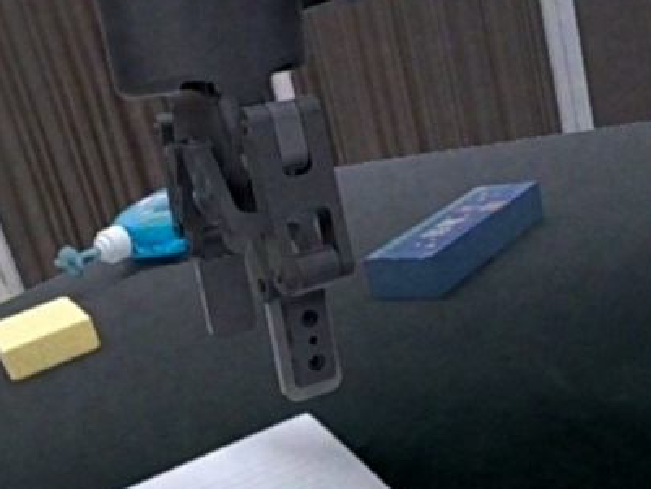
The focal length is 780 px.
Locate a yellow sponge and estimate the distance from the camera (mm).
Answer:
(31,337), 559 mm

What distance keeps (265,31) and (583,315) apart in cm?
24.5

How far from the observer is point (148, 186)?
125.4cm

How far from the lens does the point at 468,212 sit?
57.6cm

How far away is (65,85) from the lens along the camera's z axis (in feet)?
4.009

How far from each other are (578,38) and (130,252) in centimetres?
94.9

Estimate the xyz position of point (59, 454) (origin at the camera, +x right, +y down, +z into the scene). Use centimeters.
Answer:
(-14.5, 11.4, 41.4)

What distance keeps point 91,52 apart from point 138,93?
3.302 feet

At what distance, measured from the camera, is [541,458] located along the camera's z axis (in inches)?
11.93

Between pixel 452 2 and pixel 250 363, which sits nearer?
pixel 250 363

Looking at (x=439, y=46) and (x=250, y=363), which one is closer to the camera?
(x=250, y=363)

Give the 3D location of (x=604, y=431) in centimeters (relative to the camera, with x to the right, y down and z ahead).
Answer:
(10.9, 7.3, 31.1)

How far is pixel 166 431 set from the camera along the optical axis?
0.409 meters

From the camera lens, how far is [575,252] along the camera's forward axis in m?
0.521

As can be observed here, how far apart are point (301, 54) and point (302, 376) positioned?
11.5 cm

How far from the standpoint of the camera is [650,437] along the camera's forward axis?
30.0 cm

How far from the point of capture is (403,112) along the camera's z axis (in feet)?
4.249

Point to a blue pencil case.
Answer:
(453, 254)

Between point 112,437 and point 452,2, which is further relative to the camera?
point 452,2
